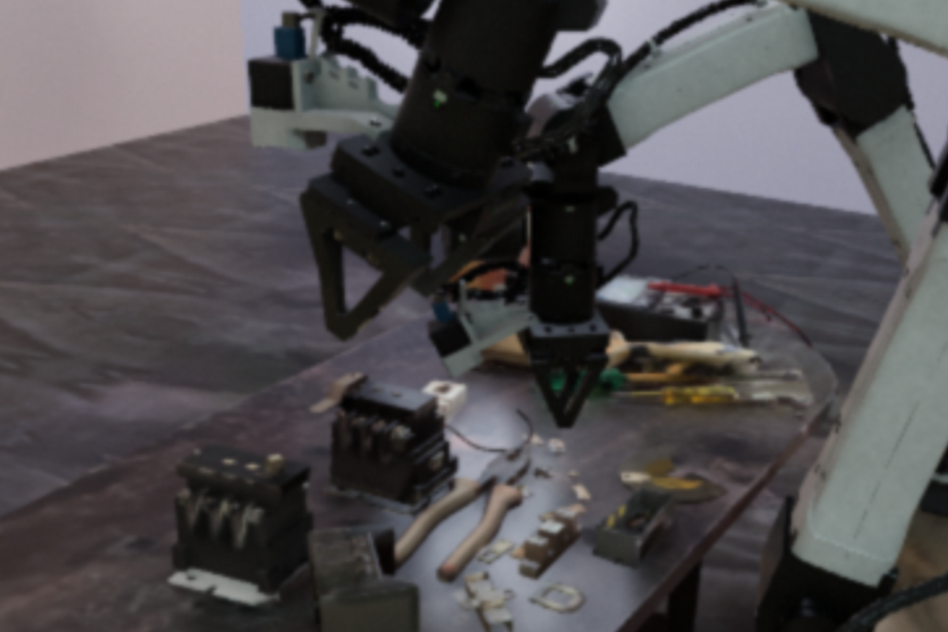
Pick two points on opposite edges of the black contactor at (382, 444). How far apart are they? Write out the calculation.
Actual size ≈ 10.7 cm
Opposite edges: (331, 430), (459, 465)
Size in the image = √((459 - 331)² + (465 - 430)²) = 133 px
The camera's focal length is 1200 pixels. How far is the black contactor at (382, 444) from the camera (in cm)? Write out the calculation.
Distance from the camera = focal length × actual size / size in the image = 1200 × 10.7 / 133 = 96.5 cm
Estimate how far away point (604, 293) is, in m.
1.336
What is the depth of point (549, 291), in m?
0.997
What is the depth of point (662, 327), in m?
1.295
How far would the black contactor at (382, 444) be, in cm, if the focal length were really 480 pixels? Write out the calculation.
Distance from the camera = focal length × actual size / size in the image = 480 × 10.7 / 133 = 38.6 cm
